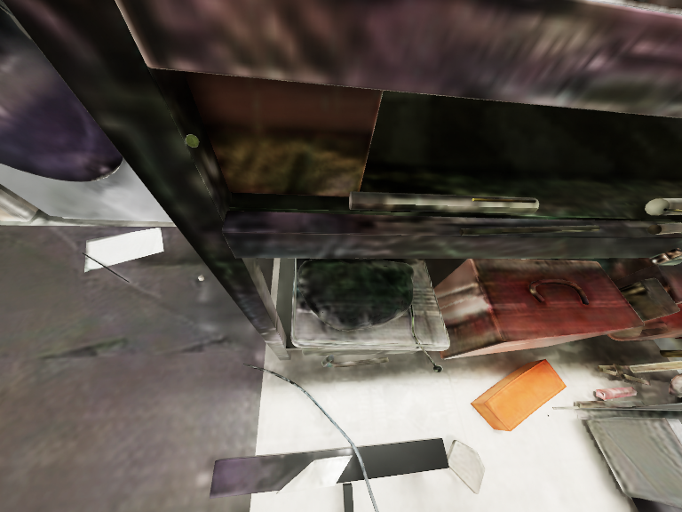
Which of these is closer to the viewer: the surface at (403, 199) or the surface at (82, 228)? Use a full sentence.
Out of the surface at (403, 199) and the surface at (82, 228), closest to the camera is the surface at (403, 199).
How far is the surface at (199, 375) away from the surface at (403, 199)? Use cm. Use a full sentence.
The surface at (199, 375) and the surface at (403, 199) sit about 91.0 cm from each other.
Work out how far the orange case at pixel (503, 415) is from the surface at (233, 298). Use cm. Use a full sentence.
Measured point to point, the orange case at pixel (503, 415) and the surface at (233, 298) are 90.3 cm apart.
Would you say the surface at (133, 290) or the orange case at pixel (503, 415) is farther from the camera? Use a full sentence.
Of the surface at (133, 290) and the orange case at pixel (503, 415), the more distant from the viewpoint is the surface at (133, 290).
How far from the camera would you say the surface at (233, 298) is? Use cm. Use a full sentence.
In camera coordinates, the surface at (233, 298) has a depth of 32.7 cm.
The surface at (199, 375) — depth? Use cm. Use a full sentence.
The distance between the camera and the surface at (199, 375) comes out to 78.2 cm.
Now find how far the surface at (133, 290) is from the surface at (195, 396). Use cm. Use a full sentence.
A straight line from the surface at (195, 396) to the surface at (133, 290) would be 50.7 cm long.
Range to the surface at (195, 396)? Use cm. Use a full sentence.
Relative to the camera, the surface at (195, 396) sits at a depth of 74.9 cm.
